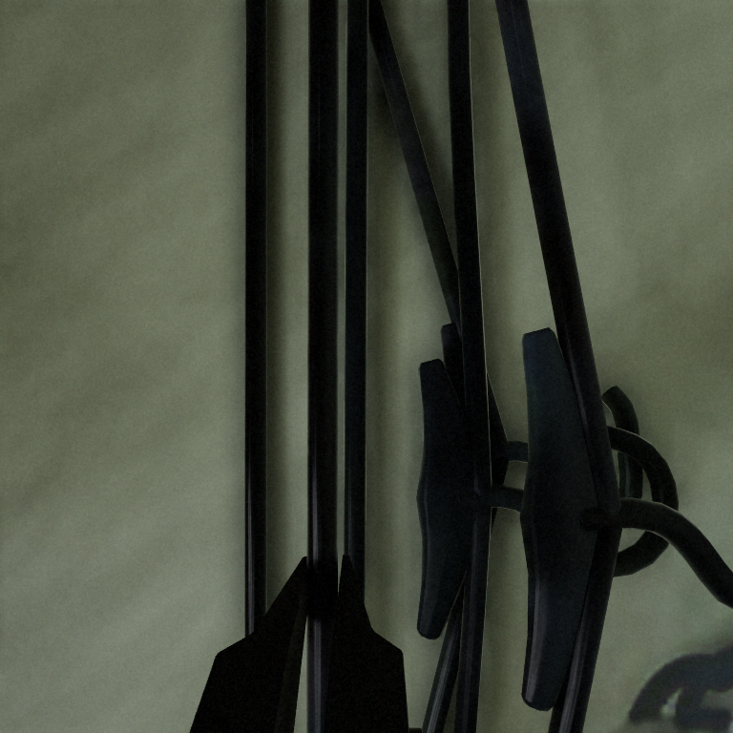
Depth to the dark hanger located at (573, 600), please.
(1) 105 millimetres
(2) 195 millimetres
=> 1
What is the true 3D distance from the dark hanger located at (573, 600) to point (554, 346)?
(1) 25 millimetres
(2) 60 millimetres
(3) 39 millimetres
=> 2
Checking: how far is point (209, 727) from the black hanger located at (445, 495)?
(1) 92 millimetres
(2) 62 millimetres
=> 1
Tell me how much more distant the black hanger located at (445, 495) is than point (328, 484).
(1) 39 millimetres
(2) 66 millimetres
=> 1
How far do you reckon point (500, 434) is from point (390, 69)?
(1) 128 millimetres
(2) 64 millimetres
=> 1
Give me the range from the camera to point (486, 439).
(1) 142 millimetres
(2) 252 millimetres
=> 1
